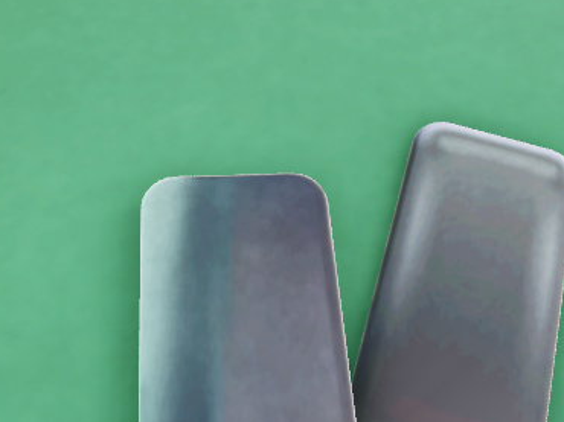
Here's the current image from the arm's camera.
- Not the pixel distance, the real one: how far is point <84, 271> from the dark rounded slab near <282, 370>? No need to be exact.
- I'd say 8 centimetres.
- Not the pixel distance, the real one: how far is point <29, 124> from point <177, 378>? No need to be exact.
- I'd say 12 centimetres.
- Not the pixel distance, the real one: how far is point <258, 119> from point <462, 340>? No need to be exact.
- I'd say 10 centimetres.
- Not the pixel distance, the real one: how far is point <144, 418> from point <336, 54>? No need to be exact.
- I'd say 16 centimetres.
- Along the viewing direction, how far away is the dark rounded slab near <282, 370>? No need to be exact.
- 18 centimetres from the camera.
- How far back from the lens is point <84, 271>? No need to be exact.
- About 22 centimetres from the camera.
